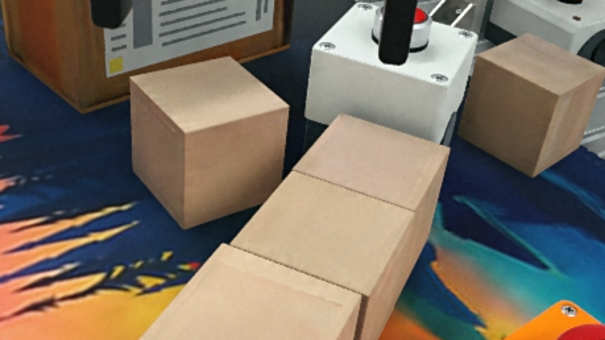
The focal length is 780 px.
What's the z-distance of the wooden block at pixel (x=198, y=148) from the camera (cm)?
Estimated at 37.4 cm.
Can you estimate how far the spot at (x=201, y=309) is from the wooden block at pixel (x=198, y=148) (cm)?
11.6 cm or so.
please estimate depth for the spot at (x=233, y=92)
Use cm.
Looks like 39.9 cm.
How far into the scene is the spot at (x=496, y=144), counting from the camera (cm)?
Depth: 48.0 cm.
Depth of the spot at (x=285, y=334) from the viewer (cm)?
Depth: 26.9 cm.
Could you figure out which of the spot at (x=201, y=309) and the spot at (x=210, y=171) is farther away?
The spot at (x=210, y=171) lies farther out.
